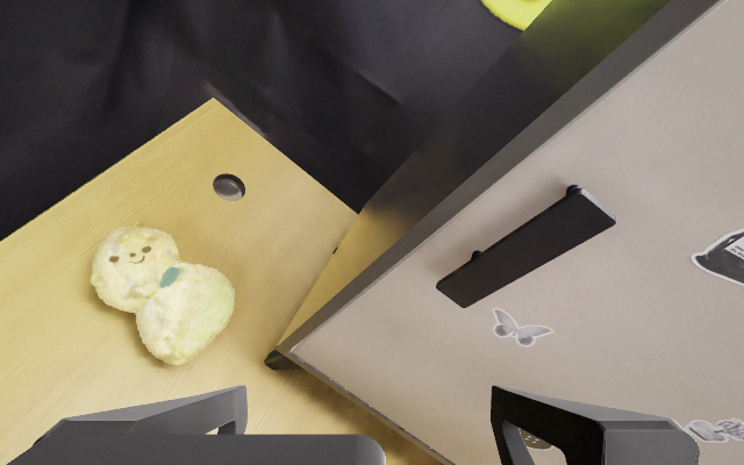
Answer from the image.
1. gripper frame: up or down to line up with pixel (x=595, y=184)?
Up.
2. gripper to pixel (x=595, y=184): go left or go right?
Right.
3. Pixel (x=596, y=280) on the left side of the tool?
No.
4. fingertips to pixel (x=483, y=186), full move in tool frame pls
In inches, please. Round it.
Right 3 inches, then up 3 inches, then forward 7 inches.
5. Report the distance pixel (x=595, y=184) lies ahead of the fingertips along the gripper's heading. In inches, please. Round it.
Roughly 5 inches.
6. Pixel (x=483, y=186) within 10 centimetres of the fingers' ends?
No.
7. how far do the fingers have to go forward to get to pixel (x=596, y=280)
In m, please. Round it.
Roughly 0.17 metres.
